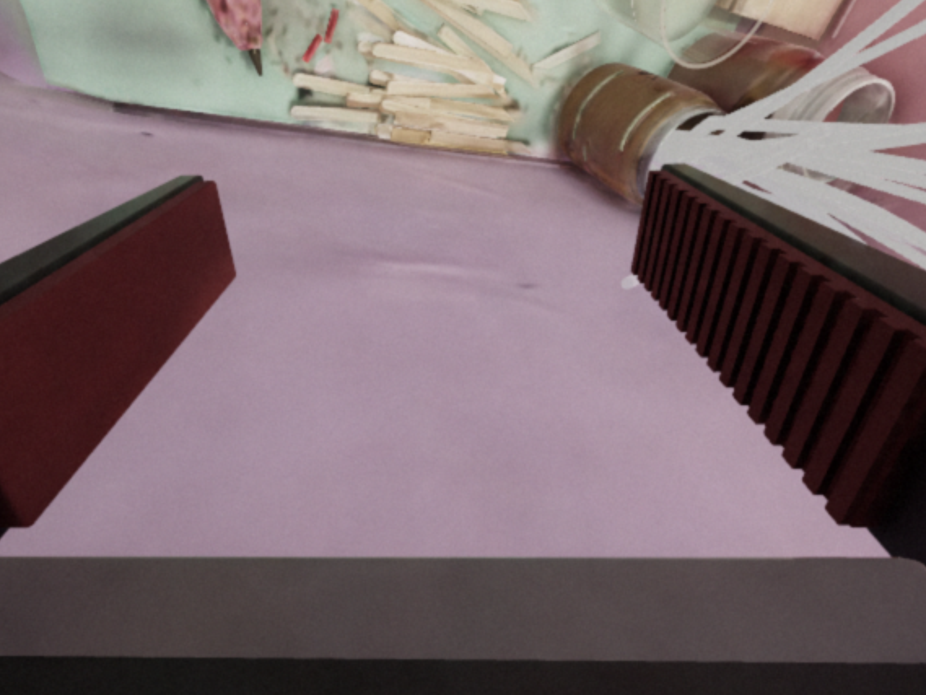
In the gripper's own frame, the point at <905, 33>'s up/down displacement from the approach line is 3cm up.
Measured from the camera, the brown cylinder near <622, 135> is 41cm away.
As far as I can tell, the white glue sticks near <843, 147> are 31cm from the camera.
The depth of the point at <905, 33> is 29cm.
